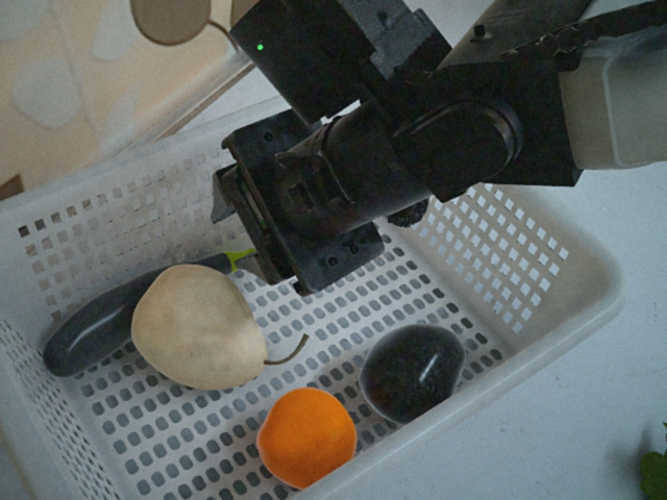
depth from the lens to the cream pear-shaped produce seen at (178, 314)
Around 47.5 centimetres.
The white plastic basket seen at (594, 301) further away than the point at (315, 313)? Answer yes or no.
No.
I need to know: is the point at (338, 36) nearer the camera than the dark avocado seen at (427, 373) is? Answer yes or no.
Yes.
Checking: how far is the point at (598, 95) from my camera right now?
Around 28.9 centimetres.
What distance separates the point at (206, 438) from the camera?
Around 49.7 centimetres.
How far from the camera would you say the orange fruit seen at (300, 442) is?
Around 45.4 centimetres.
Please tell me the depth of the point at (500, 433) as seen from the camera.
Around 52.1 centimetres.
